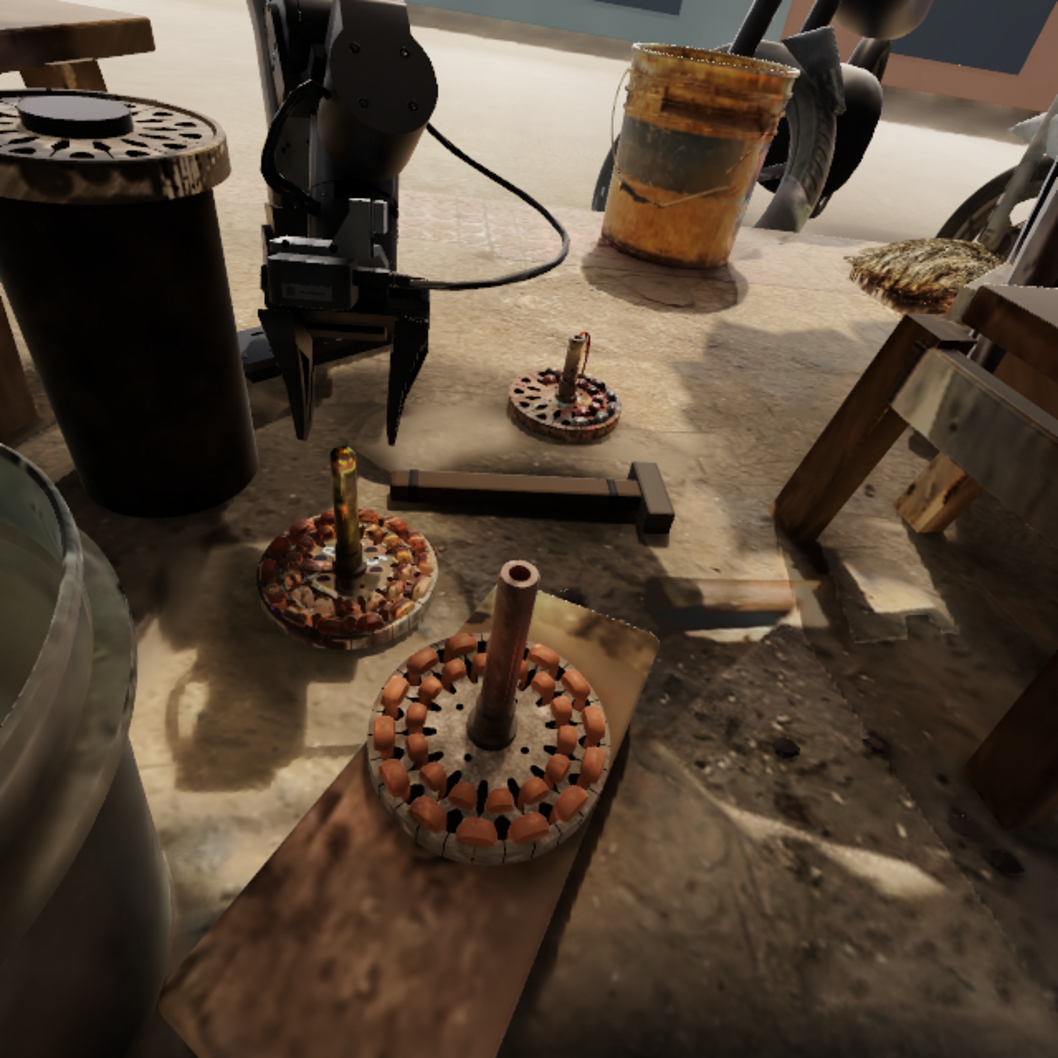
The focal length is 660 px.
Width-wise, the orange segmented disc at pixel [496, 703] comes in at 12.1 cm.
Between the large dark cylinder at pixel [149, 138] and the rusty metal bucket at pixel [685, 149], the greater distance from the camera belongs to the rusty metal bucket.
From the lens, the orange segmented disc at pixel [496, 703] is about 30.9 cm away.
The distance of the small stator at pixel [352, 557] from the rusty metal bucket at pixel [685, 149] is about 89.5 cm.
